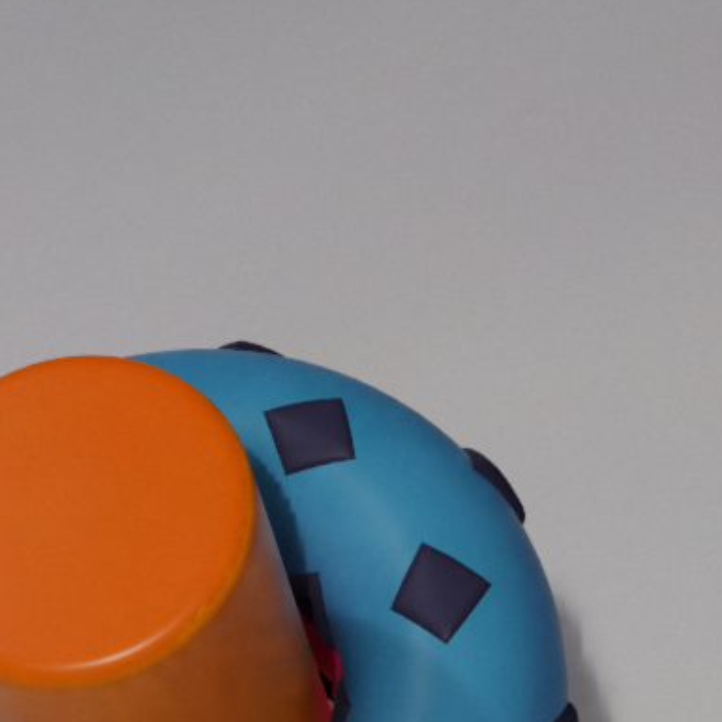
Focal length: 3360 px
estimated depth of the surface at <49, 190>: 62.1 cm
estimated depth of the surface at <657, 329>: 58.5 cm
estimated depth of the surface at <601, 387>: 58.1 cm
estimated depth of the surface at <454, 231>: 60.2 cm
